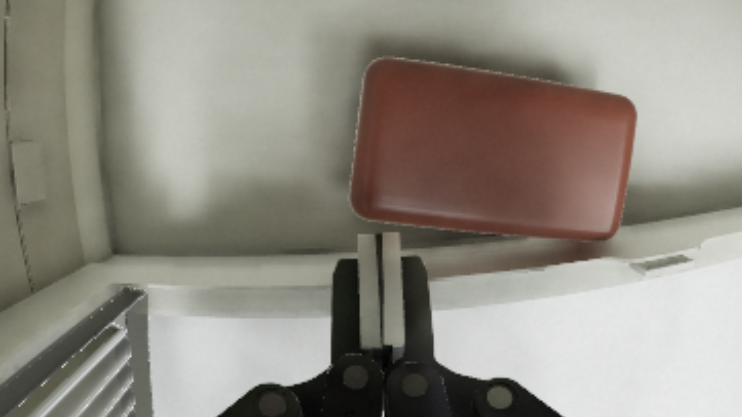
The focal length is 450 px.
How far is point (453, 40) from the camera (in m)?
0.17
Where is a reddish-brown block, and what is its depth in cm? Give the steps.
Location: (444, 138)
Endpoints: (483, 234), (503, 74)
Size in the image = sqrt((503 - 483)^2 + (234 - 74)^2) = 161 px
Physical size: about 5.3 cm
Distance from the camera = focal length * physical size / size in the image = 450 * 5.3 / 161 = 14.8 cm
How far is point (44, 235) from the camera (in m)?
0.13
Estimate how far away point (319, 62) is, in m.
0.17
